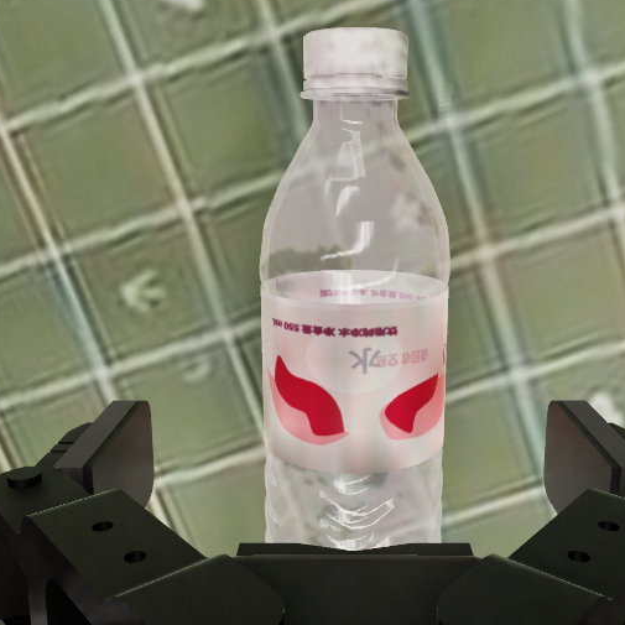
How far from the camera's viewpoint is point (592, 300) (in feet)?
0.865

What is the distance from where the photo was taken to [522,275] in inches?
10.34

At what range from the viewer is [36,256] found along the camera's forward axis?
26.8 cm

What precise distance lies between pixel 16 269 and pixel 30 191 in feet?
0.095

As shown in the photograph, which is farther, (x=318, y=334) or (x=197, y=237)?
(x=197, y=237)

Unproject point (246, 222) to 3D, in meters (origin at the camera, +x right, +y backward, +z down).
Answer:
(-0.023, -0.262, -0.032)

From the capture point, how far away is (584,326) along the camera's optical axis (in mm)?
266

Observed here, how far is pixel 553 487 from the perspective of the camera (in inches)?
5.96

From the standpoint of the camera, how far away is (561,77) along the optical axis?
0.811 ft

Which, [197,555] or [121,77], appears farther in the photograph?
[121,77]

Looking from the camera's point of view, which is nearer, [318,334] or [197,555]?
[197,555]

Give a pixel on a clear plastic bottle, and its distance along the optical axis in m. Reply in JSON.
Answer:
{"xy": [339, 277], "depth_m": 0.204}

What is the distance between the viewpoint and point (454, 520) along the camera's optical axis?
11.20 inches

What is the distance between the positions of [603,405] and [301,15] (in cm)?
17.8

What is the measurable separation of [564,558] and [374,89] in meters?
0.154

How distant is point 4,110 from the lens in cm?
25.7

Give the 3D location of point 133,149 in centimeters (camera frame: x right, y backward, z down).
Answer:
(-6.2, -25.8, -5.7)

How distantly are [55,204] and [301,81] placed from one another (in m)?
0.097
